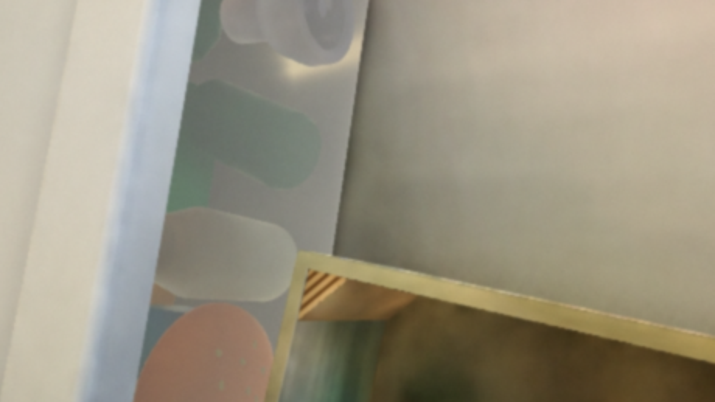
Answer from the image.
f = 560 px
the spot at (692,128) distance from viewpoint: 0.169 m
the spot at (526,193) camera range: 0.191 m
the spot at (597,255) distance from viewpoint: 0.176 m
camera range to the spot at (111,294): 0.107 m
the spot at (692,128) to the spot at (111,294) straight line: 0.169 m
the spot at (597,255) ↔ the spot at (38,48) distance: 0.167 m
